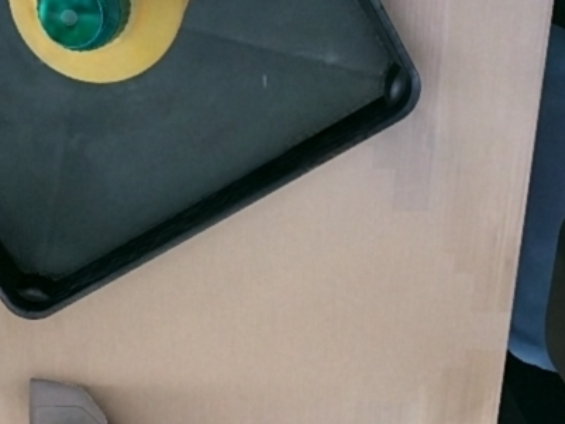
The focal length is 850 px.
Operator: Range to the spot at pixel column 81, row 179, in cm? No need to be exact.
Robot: ~51 centimetres
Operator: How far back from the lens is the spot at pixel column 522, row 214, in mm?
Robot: ~537 millimetres
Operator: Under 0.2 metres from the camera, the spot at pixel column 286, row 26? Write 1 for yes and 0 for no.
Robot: 0
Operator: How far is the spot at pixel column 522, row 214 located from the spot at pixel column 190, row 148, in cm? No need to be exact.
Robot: ~21 centimetres
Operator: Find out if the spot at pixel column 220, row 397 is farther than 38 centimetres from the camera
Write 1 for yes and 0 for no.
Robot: 1
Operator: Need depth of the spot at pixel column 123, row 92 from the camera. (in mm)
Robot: ~494 millimetres
